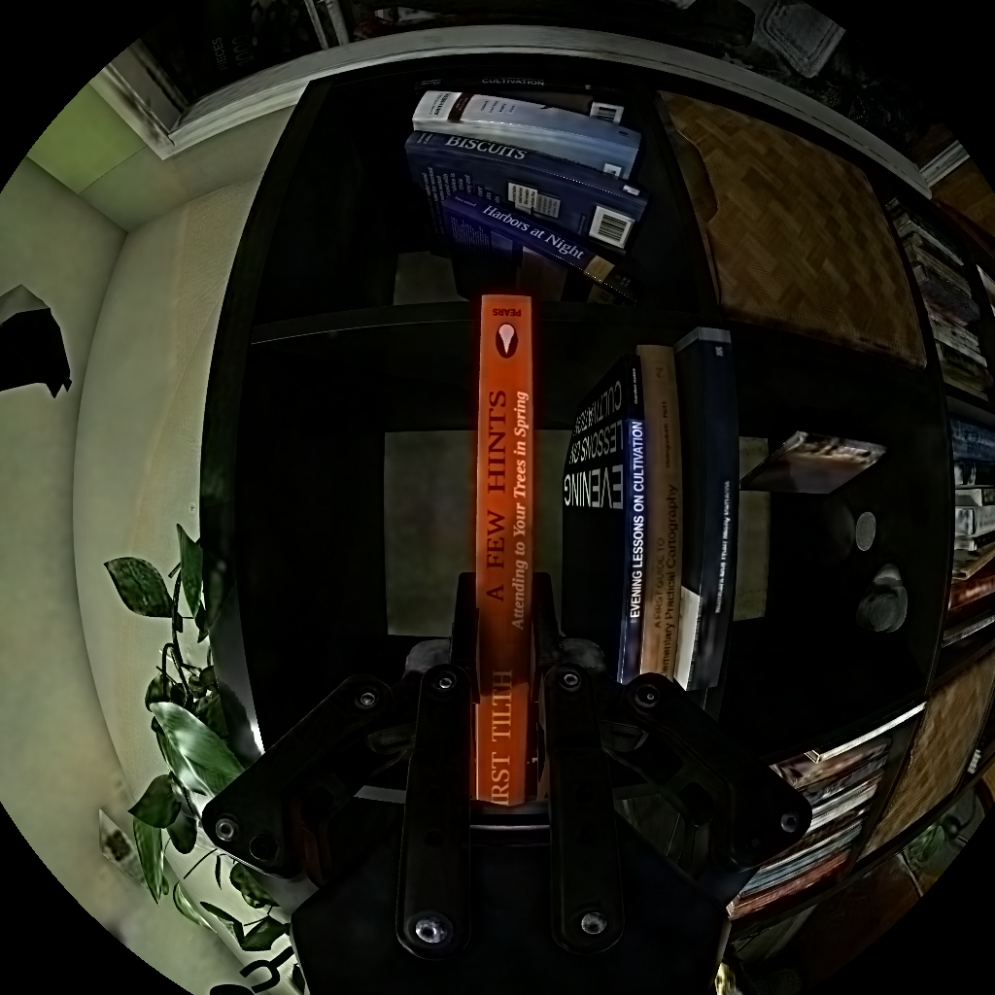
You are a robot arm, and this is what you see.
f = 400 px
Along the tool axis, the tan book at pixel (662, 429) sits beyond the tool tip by 5.4 inches.
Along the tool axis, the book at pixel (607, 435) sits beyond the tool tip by 6.7 inches.
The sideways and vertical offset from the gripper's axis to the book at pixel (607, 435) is 3.1 inches right and 0.4 inches down.
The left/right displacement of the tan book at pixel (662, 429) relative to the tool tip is 4.2 inches right.
